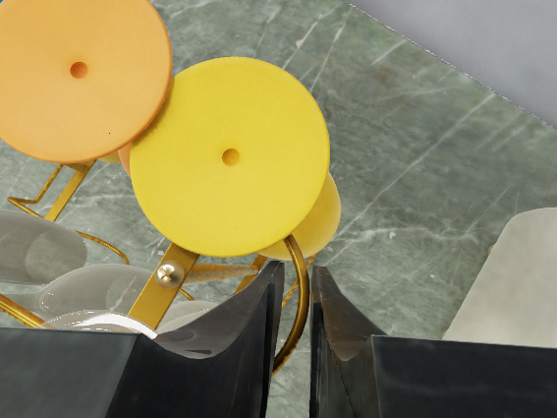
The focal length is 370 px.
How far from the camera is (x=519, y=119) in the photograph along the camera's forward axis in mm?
495

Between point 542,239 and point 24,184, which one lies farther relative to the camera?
point 24,184

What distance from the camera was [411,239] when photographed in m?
0.486

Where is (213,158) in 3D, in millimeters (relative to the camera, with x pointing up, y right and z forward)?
(19, -24, 143)

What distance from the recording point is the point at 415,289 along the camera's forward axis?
1.562ft

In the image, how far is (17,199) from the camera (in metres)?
0.461

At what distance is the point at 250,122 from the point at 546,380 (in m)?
0.126

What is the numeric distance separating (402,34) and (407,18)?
0.037 metres

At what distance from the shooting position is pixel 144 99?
143mm

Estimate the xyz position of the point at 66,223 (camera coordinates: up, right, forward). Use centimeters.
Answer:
(-2.1, -29.1, 53.2)

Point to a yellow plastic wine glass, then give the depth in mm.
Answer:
(210, 196), 140 mm

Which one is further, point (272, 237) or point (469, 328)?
point (469, 328)

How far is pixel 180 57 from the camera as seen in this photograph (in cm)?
55.2

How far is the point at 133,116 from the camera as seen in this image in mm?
142

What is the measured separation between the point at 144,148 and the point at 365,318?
4.07 inches

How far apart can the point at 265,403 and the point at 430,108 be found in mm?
494

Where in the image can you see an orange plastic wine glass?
[47,75]

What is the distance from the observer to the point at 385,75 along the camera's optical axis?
52.1 cm

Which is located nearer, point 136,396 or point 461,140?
point 136,396
